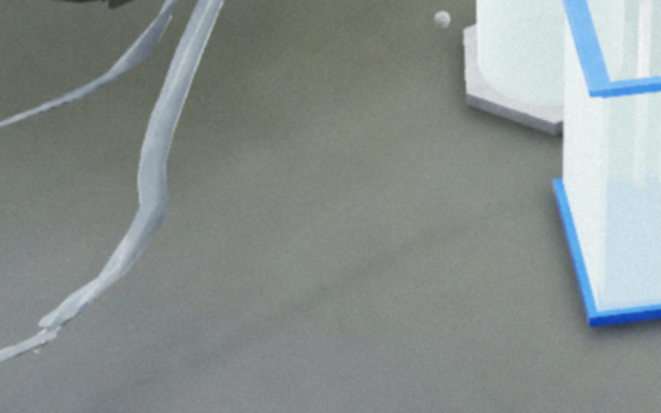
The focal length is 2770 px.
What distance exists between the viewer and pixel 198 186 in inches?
38.63

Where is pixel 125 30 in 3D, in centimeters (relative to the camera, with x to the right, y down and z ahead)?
(-7.7, -6.6, 104.5)

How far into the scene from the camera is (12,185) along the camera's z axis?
98.6 centimetres

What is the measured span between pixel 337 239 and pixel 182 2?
0.473 ft

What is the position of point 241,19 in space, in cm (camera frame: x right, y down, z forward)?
(-3.4, -7.0, 104.6)

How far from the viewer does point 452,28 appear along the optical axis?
3.401ft

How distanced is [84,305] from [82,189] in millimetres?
202

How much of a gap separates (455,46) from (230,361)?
6.88 inches

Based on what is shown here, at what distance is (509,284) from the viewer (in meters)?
0.938

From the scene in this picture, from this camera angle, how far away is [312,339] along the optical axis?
36.41 inches

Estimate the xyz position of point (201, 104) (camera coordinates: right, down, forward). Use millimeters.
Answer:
(-47, -37, 1012)

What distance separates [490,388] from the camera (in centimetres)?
90.5

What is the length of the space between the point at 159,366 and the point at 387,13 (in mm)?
194

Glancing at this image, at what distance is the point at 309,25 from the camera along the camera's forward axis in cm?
104.2

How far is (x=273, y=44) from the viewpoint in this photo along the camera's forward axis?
1.035 meters

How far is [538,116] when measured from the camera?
38.94 inches
